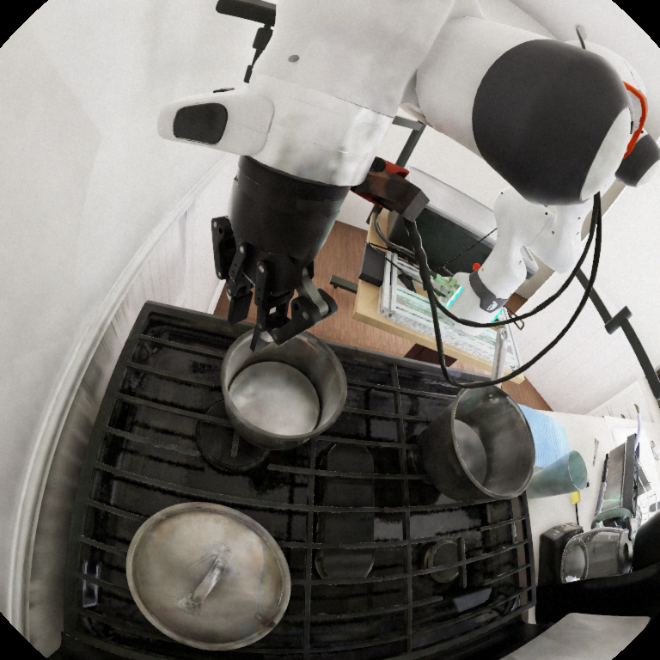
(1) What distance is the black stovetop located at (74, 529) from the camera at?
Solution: 8.0 inches
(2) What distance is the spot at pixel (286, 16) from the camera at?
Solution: 3.3 inches
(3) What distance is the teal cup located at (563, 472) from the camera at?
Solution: 15.8 inches
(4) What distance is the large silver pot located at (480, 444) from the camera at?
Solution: 18.9 inches
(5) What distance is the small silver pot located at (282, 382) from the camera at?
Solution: 17.0 inches
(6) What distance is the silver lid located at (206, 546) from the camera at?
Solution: 10.2 inches
